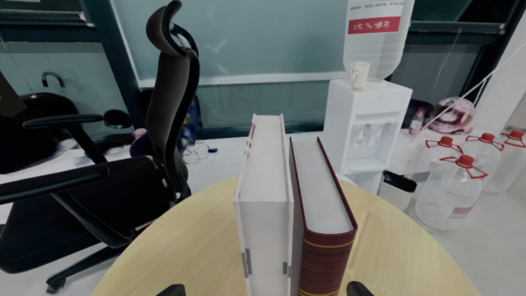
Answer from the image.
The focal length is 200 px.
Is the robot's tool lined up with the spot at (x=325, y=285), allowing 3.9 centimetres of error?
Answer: no
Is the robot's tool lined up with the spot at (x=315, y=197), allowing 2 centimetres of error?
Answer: no
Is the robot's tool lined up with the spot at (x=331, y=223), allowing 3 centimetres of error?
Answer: no
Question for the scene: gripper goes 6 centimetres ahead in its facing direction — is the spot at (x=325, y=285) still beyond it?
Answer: yes
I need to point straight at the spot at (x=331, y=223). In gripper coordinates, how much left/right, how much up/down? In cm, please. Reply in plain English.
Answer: To center the spot at (x=331, y=223) on the tool axis, the gripper moves 4.6 centimetres to the right and 1.9 centimetres down.
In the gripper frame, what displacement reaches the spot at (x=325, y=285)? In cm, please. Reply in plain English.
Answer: Measured from the fingertips in the tool frame, the spot at (x=325, y=285) lies 4.4 centimetres to the right, 8.3 centimetres down and 8.3 centimetres forward.
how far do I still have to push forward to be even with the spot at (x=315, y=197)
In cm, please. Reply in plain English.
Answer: Along the tool axis, the spot at (x=315, y=197) sits beyond the tool tip by 10.7 centimetres.
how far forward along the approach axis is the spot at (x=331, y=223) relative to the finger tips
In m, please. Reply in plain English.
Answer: Projected onto the approach axis, the distance from the fingertips to the spot at (x=331, y=223) comes to 0.079 metres.
